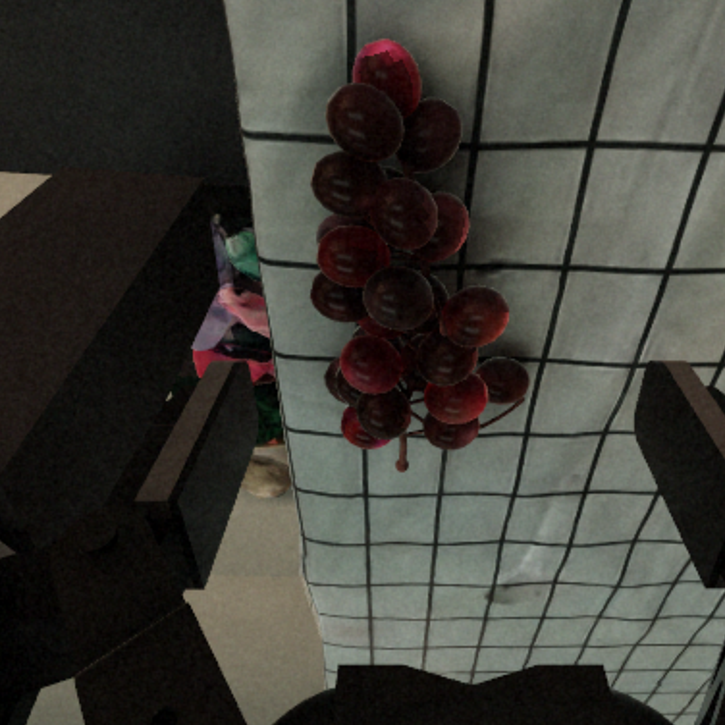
(1) Which of pixel (440,369) and pixel (78,324) is at the greater distance from the camera?
Solution: Pixel (78,324).
(2) Could you estimate how far pixel (130,654) is from the camera? Roughly is fine.
Solution: 7cm.
(3) Which one is closer up, pixel (112,390) or pixel (319,288)?
Solution: Pixel (319,288).
(4) Between pixel (375,199) and pixel (43,143), what's closest to the camera?
Solution: Pixel (375,199).
(5) Measure the straight-line distance from pixel (130,654) to pixel (43,143). Roughly is fine.
Solution: 88cm.
